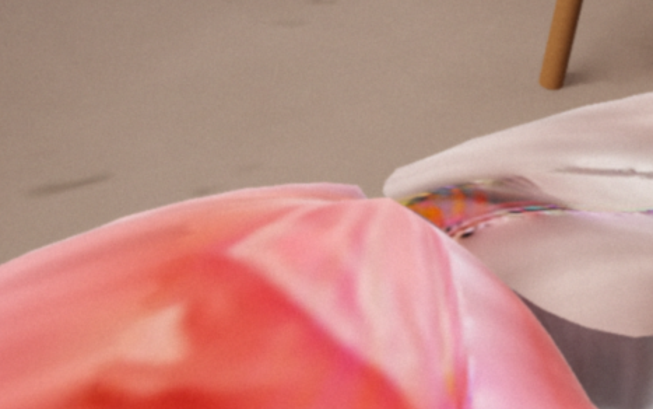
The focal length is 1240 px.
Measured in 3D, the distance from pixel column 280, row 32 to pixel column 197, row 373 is 141 centimeters.
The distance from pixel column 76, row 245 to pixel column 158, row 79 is 124 centimeters.
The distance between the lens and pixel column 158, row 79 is 163 centimeters.
